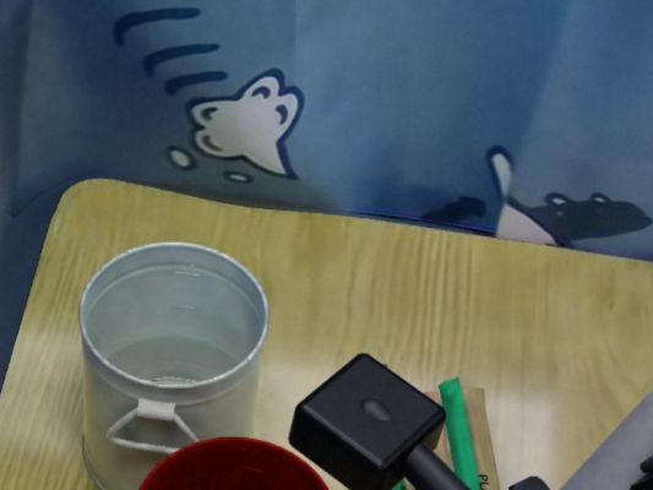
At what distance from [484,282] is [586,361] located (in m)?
0.082

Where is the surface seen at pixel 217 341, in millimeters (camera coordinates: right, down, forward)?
(-61, 53, 971)

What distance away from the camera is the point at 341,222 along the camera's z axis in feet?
3.621

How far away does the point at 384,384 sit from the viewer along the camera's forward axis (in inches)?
25.05

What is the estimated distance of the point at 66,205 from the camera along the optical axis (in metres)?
1.093

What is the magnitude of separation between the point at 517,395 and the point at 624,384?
0.066 meters

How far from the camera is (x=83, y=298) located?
89.2cm

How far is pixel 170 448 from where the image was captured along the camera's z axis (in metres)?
0.893

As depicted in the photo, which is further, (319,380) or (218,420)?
(319,380)

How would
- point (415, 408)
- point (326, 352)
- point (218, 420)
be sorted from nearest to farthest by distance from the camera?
point (415, 408)
point (218, 420)
point (326, 352)

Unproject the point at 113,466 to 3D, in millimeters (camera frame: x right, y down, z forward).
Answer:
(-113, 117, 926)

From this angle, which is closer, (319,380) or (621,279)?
(319,380)

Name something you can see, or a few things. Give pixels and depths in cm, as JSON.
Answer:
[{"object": "tan straw", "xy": [480, 422], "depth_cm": 100.1}]

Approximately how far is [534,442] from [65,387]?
0.270 m

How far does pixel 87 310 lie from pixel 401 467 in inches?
12.89

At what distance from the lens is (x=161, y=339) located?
3.213ft

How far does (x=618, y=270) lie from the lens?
109.8 cm

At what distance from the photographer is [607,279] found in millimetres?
1091
